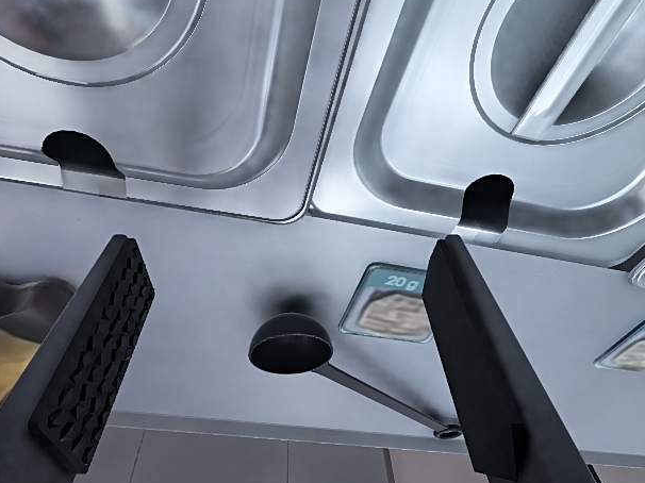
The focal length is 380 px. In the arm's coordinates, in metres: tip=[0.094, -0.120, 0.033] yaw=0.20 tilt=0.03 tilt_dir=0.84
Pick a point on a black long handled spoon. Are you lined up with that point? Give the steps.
Black long handled spoon: at (293, 347)
Where the gripper would land: (288, 190)
Offset right in the picture ≈ 0.000 m
Offset up in the picture ≈ -0.097 m
Picture right, in the arm's axes = (cos(yaw), sin(yaw)) = (cos(0.20), sin(0.20)) = (0.980, 0.199)
Picture up, in the arm's axes = (-sin(yaw), cos(yaw)) = (-0.199, 0.980)
Move = offset right × picture right + offset up × picture up = 0.000 × (0.980, 0.199) + (-0.097) × (-0.199, 0.980) = (0.019, -0.095) m
Target = tip + move = (0.094, -0.120) + (0.019, -0.095) = (0.113, -0.215) m
Distance to move = √(0.019² + (-0.095)²) = 0.097 m
Lined up (within 0.02 m)? 0.097 ≥ 0.02, so no
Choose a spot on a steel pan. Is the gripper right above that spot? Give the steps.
Steel pan: at (88, 155)
Where the gripper would land: (288, 190)
Offset right in the picture ≈ -0.076 m
Offset up in the picture ≈ 0.010 m
Picture right, in the arm's axes = (cos(yaw), sin(yaw)) = (cos(0.20), sin(0.20)) = (0.980, 0.199)
Picture up, in the arm's axes = (-sin(yaw), cos(yaw)) = (-0.199, 0.980)
Move = offset right × picture right + offset up × picture up = -0.076 × (0.980, 0.199) + 0.010 × (-0.199, 0.980) = (-0.076, -0.005) m
Target = tip + move = (0.094, -0.120) + (-0.076, -0.005) = (0.018, -0.125) m
Distance to move = √((-0.076)² + (-0.005)²) = 0.076 m
Lined up (within 0.02 m)? 0.076 ≥ 0.02, so no
